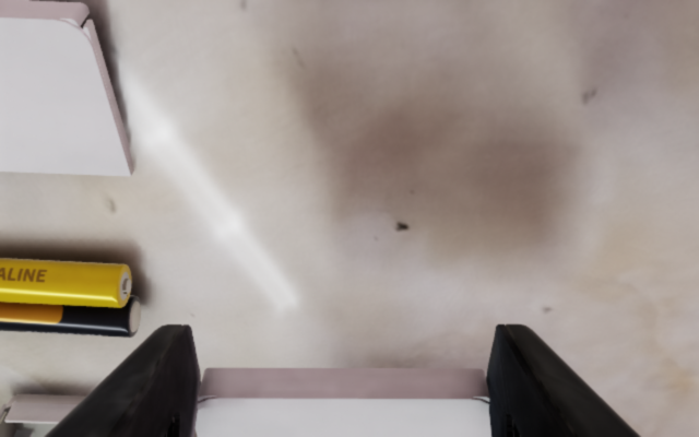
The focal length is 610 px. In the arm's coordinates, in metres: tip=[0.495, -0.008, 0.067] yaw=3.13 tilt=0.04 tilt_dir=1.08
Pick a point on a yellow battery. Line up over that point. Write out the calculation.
Yellow battery: at (50, 280)
Spot straight below the gripper: (349, 197)
Offset right in the image ≈ -0.069 m
Offset up in the image ≈ -0.018 m
Image right, in the arm's axes = (cos(yaw), sin(yaw)) = (cos(3.13), sin(3.13)) = (-1.000, 0.012)
Image up, in the arm's axes = (-sin(yaw), cos(yaw)) = (-0.012, -1.000)
Move = offset right × image right + offset up × image up = -0.069 × (-1.000, 0.012) + (-0.018) × (-0.012, -1.000) = (0.069, 0.017) m
Target = tip + move = (0.495, -0.008) + (0.069, 0.017) = (0.564, 0.009) m
Distance to move = √(0.069² + 0.017²) = 0.071 m
Lined up before the move (within 0.02 m)? 0.071 ≥ 0.02, so no
